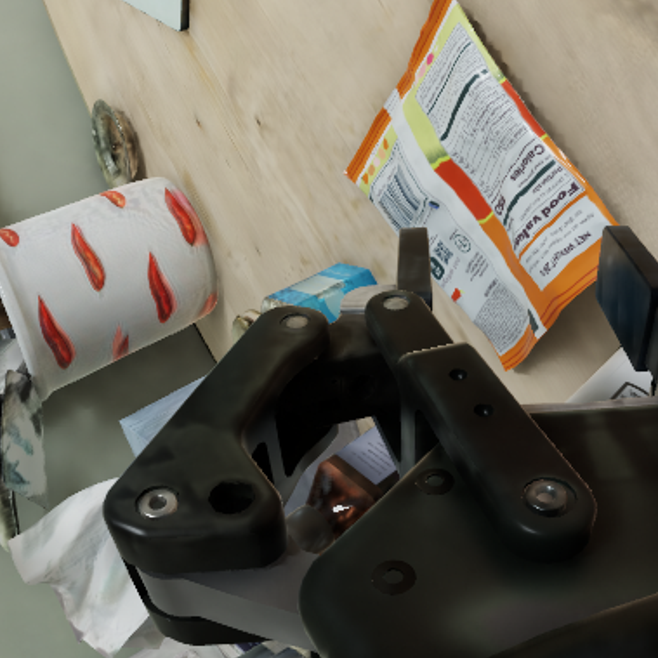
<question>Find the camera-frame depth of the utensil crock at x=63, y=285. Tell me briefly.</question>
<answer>Its depth is about 0.460 metres.</answer>
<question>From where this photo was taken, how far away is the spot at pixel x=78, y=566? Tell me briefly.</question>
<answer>It's about 0.410 metres away.</answer>
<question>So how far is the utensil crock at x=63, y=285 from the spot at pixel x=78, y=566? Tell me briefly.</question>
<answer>0.200 metres or so.</answer>
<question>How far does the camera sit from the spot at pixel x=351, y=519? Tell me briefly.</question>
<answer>The depth is 0.305 metres.</answer>
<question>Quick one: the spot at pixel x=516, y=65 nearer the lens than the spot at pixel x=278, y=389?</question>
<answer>No</answer>
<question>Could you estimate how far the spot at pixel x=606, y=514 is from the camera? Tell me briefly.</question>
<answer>0.076 metres from the camera.</answer>
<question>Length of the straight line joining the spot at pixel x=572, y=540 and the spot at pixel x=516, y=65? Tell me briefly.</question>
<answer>About 0.224 metres apart.</answer>
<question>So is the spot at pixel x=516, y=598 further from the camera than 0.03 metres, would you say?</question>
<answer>Yes</answer>
